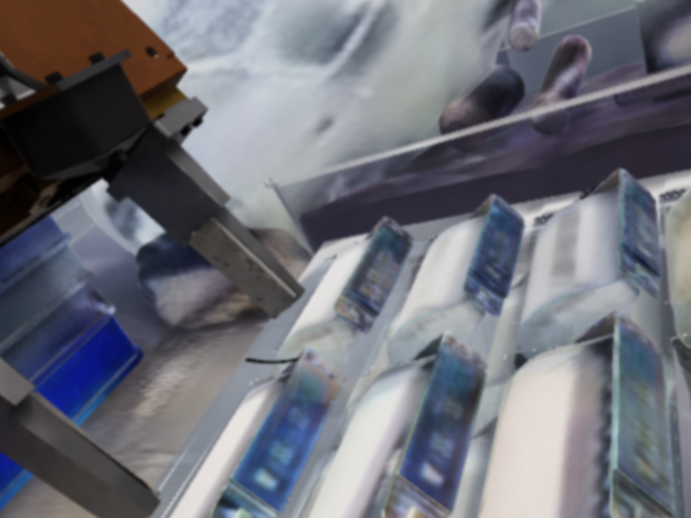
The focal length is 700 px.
Q1. i need the depth for the module at x=590, y=281
In centimetres, please. Roughly is fine.
A1. 22 centimetres

Q2. I want to know how far the surface at x=313, y=434 is from the module at x=590, y=281. In centimetres, please. Roughly is fine.
A2. 10 centimetres

Q3. Is it the surface at x=618, y=333 or the surface at x=498, y=313 that's farther from the camera?
A3. the surface at x=498, y=313

Q4. camera to the surface at x=406, y=337 longer than camera to the surface at x=253, y=486? Reply YES or NO.
A4. YES

Q5. Camera-to-surface at x=86, y=83 range in centimetres? Roughly is fine.
A5. 16 centimetres

